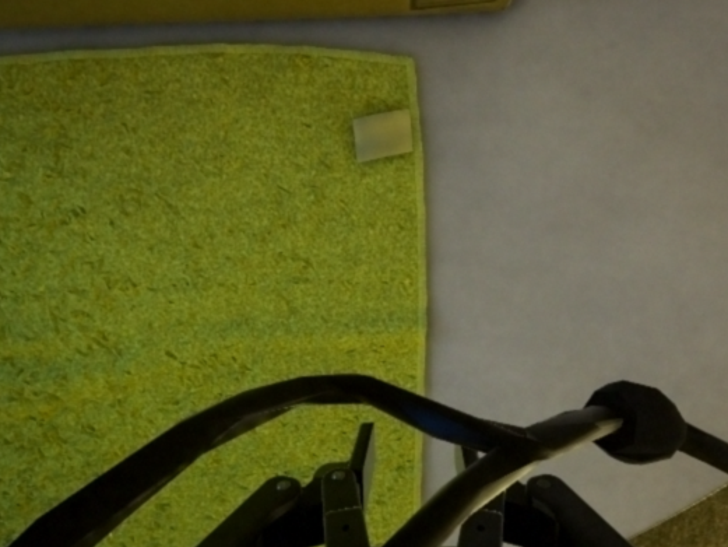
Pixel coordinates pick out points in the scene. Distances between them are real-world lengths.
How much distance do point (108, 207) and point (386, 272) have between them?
0.516ft

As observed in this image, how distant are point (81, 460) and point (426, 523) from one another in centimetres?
31.1

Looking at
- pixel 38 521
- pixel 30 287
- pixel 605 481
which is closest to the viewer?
pixel 38 521

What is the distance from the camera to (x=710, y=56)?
203 millimetres

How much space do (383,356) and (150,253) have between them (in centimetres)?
14.4

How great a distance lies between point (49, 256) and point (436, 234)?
22.0cm

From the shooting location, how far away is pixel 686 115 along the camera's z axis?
0.687 ft

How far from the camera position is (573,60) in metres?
0.21

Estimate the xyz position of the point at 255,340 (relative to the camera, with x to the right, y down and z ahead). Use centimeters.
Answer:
(-6.2, 4.0, 25.7)

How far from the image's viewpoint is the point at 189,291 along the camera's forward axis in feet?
0.84

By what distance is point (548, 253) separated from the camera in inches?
9.09

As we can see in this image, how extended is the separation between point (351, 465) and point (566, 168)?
0.18 metres

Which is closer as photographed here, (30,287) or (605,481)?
(605,481)

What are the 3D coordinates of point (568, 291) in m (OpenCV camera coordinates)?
(0.119, 0.011, 0.233)

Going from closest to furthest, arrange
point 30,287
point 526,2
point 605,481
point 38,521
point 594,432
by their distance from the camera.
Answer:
point 38,521 < point 594,432 < point 526,2 < point 605,481 < point 30,287

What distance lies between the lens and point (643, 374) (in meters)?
0.23

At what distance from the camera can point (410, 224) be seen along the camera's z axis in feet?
0.77

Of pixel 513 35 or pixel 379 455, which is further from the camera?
pixel 379 455

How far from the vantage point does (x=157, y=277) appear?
259 mm

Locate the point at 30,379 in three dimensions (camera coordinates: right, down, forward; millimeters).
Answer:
(-196, 64, 277)

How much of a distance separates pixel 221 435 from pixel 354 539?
76 mm

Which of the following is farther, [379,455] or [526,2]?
[379,455]

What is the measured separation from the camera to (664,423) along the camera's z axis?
71 millimetres
